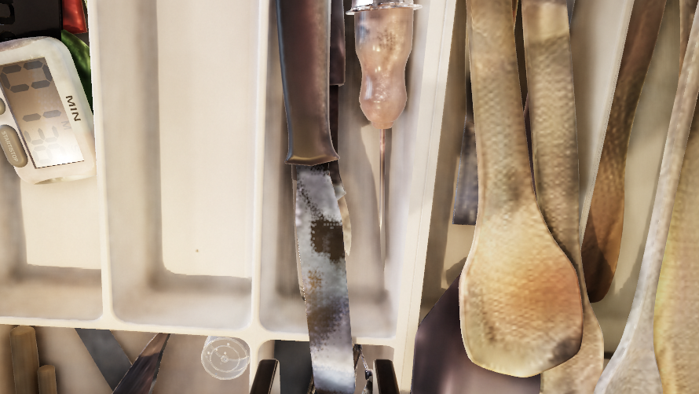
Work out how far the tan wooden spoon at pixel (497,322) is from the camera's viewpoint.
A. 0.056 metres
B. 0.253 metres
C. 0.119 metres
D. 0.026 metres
B
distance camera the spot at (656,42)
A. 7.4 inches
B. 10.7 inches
B
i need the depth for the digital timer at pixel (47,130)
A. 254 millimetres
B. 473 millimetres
A
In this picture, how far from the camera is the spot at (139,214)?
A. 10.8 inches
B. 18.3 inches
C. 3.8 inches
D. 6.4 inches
A
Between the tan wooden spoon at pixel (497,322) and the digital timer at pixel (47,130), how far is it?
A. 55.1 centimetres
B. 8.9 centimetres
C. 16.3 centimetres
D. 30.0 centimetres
D
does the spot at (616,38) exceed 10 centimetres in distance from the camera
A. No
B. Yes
B
